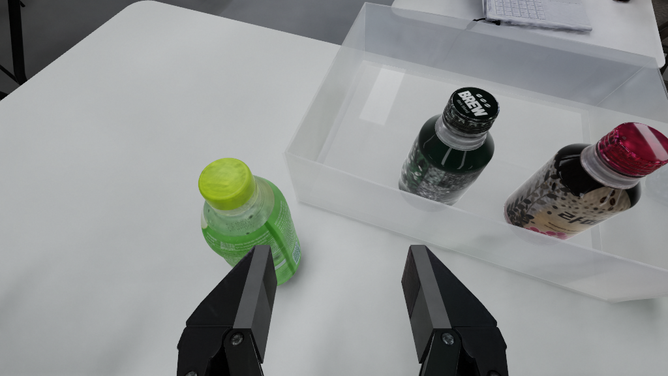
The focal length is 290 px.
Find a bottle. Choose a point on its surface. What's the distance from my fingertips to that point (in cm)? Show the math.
Where the fingertips would meet: at (339, 256), depth ~ 13.7 cm
Bottle: at (544, 203), depth ~ 25.5 cm
Forward = object depth - fingertip depth = 25.5 - 13.7 = 11.8 cm
Right of the fingertips ~ 18.1 cm
Down from the fingertips ~ -1.8 cm
Distance = sqrt(forward**2 + right**2 + down**2) = sqrt(11.8**2 + 18.1**2 + (-1.8)**2) = 21.7 cm
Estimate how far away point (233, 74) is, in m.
0.44
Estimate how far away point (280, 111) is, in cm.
40.1
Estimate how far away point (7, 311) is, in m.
0.27
